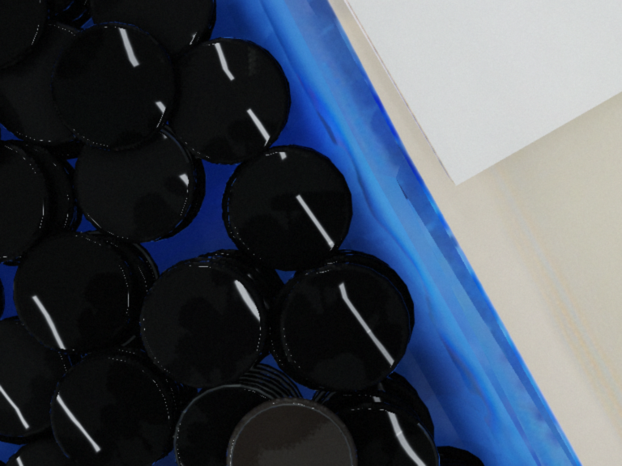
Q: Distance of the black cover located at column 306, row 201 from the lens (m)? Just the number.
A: 0.20
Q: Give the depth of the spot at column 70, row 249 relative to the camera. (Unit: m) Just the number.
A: 0.20
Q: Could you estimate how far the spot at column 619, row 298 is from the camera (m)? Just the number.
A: 0.22
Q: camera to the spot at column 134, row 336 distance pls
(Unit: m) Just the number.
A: 0.21
